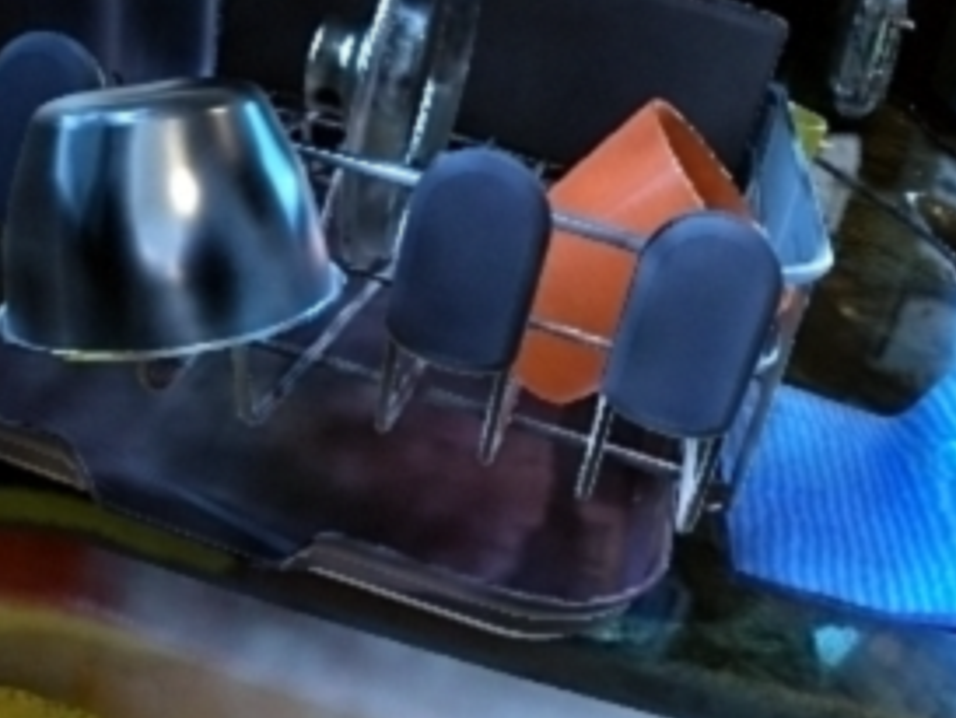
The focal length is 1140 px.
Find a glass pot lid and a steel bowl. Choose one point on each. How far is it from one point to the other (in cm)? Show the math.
Glass pot lid: pixel (351, 61), depth ≈ 40.8 cm
Steel bowl: pixel (194, 215), depth ≈ 24.4 cm
Offset in the image plane ≈ 9.6 cm
Depth offset = 40.8 − 24.4 = 16.4 cm
Total distance = √(offset in the image plane² + depth offset²) = √(9.6² + 16.4²) = 19.0 cm
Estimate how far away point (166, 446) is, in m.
0.37
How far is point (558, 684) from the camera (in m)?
0.35
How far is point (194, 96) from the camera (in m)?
0.25
